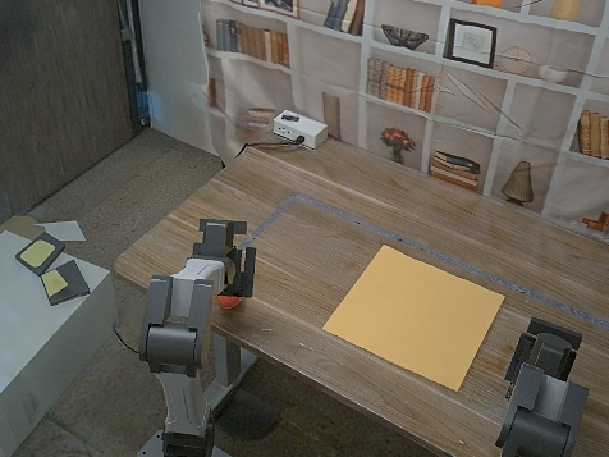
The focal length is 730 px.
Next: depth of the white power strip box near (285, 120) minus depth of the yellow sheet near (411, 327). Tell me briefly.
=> 0.47 m more distance.
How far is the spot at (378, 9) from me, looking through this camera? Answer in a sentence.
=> The depth is 1.74 m.
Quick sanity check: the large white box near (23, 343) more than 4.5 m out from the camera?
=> no
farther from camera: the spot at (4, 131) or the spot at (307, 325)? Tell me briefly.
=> The spot at (4, 131), by depth.
